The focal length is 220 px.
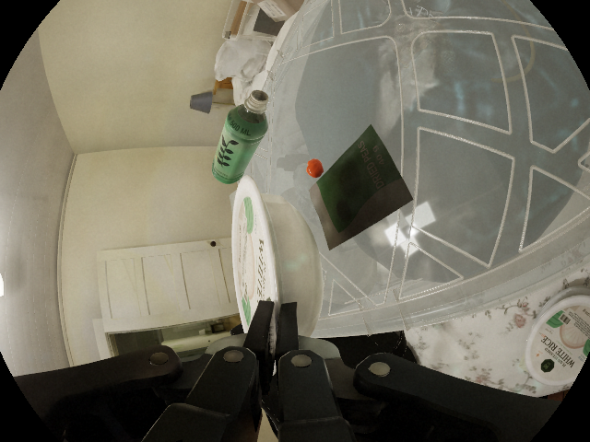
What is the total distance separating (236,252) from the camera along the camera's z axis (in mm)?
199

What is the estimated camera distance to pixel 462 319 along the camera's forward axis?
0.974 feet

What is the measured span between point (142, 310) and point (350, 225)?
193.7cm

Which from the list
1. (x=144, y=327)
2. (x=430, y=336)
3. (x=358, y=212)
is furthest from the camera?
(x=144, y=327)

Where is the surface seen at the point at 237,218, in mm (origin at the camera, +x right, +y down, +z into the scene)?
(-49, -2, 184)

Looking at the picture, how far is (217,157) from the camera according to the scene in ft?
1.177

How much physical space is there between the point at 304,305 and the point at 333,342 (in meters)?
0.420

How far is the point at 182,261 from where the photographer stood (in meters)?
1.758

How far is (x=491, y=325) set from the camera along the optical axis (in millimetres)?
238

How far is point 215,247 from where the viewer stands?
193.8 centimetres

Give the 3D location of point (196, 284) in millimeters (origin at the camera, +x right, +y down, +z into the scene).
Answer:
(-848, 554, 1739)

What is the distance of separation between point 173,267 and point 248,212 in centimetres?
188.6

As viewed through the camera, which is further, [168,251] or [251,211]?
[168,251]

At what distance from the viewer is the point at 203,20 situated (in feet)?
3.453

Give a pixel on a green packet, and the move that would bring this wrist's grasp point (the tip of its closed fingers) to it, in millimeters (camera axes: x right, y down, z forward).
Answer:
(338, 200), offset (43, -62, 90)

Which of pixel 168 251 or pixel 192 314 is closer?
pixel 192 314

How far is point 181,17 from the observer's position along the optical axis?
3.125 feet

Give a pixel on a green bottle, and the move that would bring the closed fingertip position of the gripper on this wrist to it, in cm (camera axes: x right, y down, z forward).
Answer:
(250,119), offset (-5.4, -18.4, 18.6)

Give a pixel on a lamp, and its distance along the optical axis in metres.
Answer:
[195,104], 1.490 metres

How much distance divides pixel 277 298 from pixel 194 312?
189.9cm
